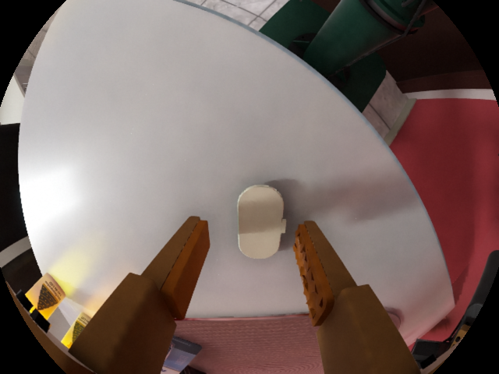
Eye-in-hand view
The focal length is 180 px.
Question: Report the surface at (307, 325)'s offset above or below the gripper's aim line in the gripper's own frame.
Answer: 91 mm down.

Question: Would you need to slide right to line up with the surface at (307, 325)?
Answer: Yes.

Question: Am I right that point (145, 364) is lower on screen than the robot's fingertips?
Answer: Yes.

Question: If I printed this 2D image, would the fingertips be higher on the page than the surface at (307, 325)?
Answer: Yes.

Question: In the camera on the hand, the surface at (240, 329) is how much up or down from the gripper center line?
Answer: 94 mm down.

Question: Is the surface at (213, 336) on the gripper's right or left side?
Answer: left

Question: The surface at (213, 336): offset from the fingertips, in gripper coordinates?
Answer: 31 mm left / 117 mm down / 8 mm forward.

